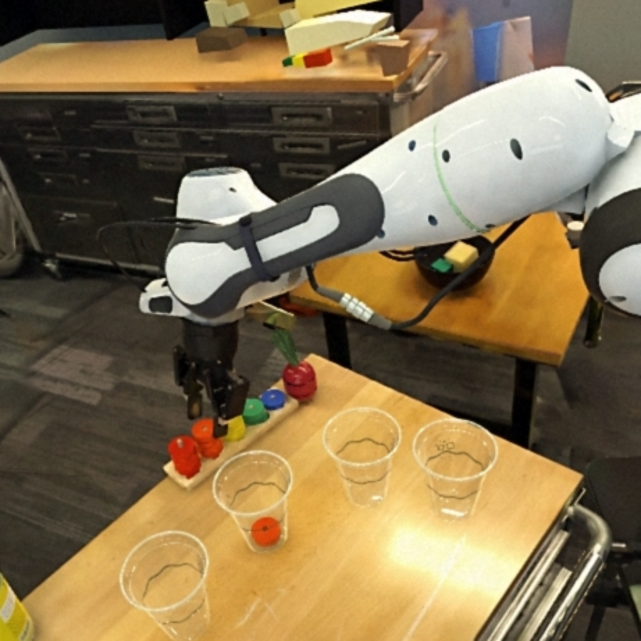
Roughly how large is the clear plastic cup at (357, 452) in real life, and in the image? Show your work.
Real size ≈ 11.5 cm
Edge pixels: (346, 494), (369, 407)
Size in pixels = √((369 − 346)² + (494 − 407)²) = 90 px
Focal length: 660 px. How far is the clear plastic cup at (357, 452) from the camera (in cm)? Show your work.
Depth = focal length × real size / size in pixels = 660 × 11.5 / 90 = 84.3 cm
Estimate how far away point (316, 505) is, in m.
0.85
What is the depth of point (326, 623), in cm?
73.0
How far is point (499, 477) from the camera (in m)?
0.84
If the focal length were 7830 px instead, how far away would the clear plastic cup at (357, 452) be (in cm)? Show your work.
Depth = focal length × real size / size in pixels = 7830 × 11.5 / 90 = 1000.5 cm
